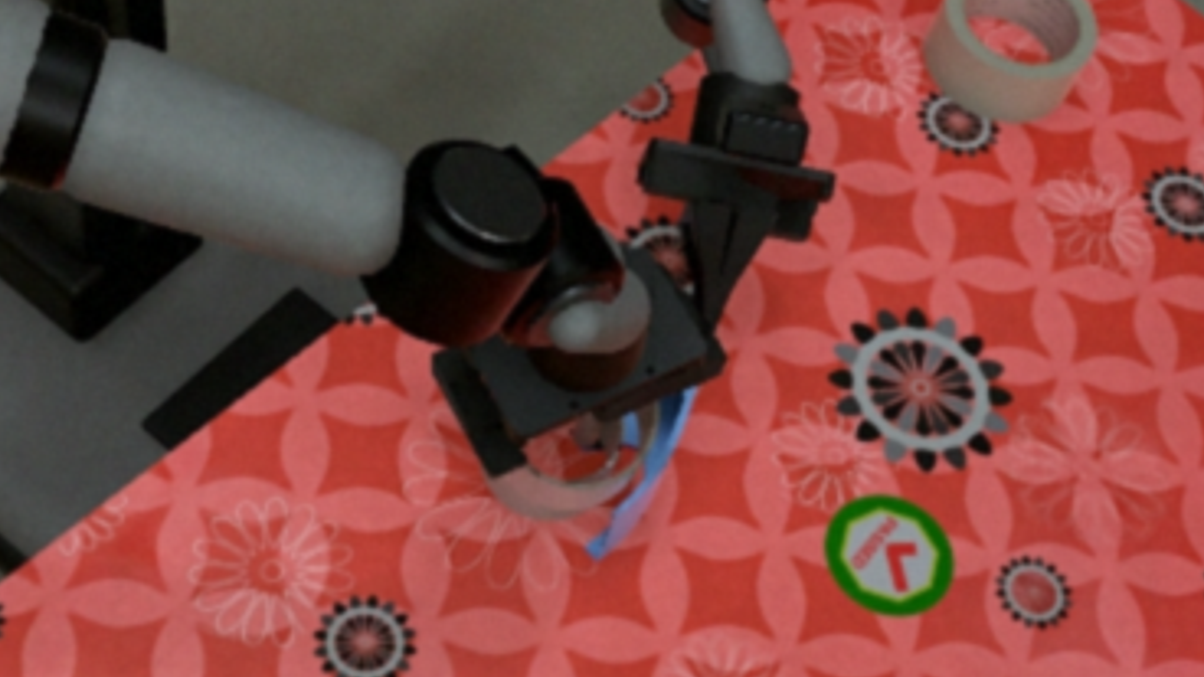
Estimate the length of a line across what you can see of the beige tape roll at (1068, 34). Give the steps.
Physical size ≈ 9.9 cm
Edges: (939, 5), (1079, 75)
Size in the image = sqrt((1079 - 939)^2 + (75 - 5)^2) = 157 px
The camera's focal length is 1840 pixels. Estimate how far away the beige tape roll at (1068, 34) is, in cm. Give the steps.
Distance = focal length * physical size / size in the image = 1840 * 9.9 / 157 = 116.0 cm
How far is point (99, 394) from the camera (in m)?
1.619
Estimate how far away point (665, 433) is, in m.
1.044
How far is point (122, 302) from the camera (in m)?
1.643
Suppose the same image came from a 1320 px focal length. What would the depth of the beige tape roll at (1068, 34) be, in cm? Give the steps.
Distance = focal length * physical size / size in the image = 1320 * 9.9 / 157 = 83.2 cm
